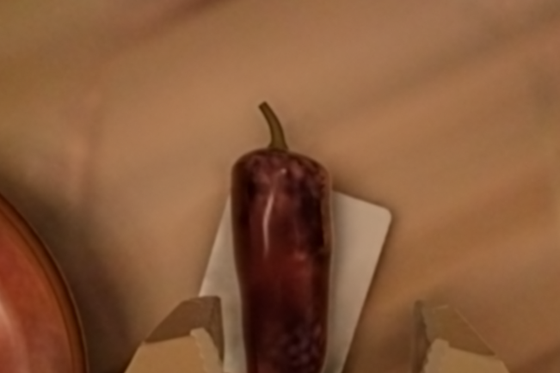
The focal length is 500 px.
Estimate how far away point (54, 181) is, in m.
0.24
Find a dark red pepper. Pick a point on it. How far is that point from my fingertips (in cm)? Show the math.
Where the fingertips would meet: at (311, 321), depth ≈ 18.2 cm
Dark red pepper: at (273, 195), depth ≈ 19.3 cm
Ahead = object depth - fingertip depth = 19.3 - 18.2 = 1.1 cm
Right of the fingertips ≈ -1.5 cm
Down from the fingertips ≈ -4.7 cm
Distance = √(ahead² + right² + down²) = √(1.1² + (-1.5)² + (-4.7)²) = 5.1 cm
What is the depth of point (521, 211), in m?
0.26
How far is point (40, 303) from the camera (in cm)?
22.3
